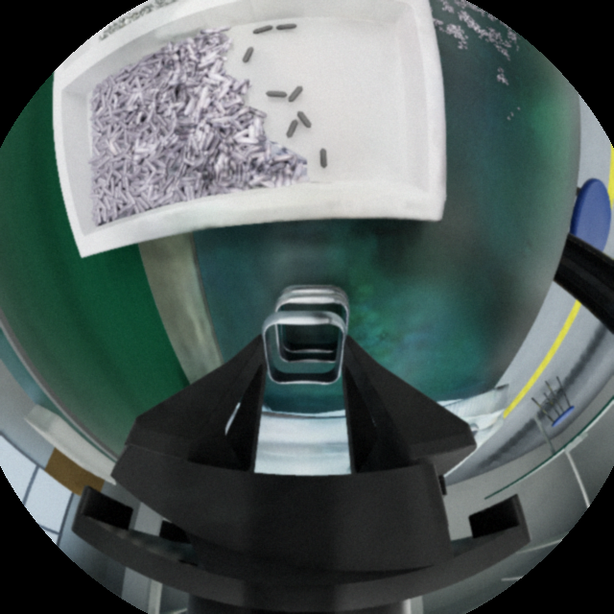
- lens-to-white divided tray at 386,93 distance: 7.0 cm
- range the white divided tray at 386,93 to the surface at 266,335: 12.3 cm
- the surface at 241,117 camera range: 7.4 cm
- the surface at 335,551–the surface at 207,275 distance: 13.2 cm
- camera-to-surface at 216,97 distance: 6.8 cm
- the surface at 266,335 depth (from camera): 10.5 cm
